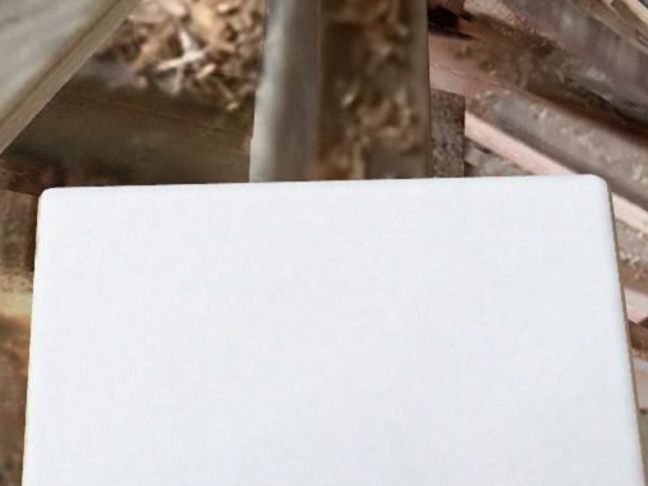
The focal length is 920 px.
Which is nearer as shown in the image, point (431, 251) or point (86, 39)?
point (431, 251)

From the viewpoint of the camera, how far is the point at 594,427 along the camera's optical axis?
73 mm

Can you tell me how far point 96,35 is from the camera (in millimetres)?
267

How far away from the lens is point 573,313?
0.246ft

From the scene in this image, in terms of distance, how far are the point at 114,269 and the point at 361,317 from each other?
2.1 centimetres

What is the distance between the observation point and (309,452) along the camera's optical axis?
7.3 centimetres

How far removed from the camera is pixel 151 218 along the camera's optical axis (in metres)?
0.080

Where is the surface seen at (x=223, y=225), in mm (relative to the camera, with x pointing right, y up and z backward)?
(-9, 1, -79)

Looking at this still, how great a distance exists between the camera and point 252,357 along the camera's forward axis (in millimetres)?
76

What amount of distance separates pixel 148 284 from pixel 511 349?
31mm

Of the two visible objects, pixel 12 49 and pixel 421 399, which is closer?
pixel 421 399

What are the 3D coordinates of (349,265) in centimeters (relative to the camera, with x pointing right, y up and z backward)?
(0.2, -0.2, -7.7)

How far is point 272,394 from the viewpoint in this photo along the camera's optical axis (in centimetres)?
7.5

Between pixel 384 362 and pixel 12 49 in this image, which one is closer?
pixel 384 362

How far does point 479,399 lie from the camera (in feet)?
0.242

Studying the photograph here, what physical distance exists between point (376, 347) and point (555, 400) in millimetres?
15

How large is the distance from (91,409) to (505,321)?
1.36 inches

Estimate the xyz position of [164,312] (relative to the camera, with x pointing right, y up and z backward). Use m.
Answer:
(-0.013, -0.006, -0.077)

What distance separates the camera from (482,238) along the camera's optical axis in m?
0.077

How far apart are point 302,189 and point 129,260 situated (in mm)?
16
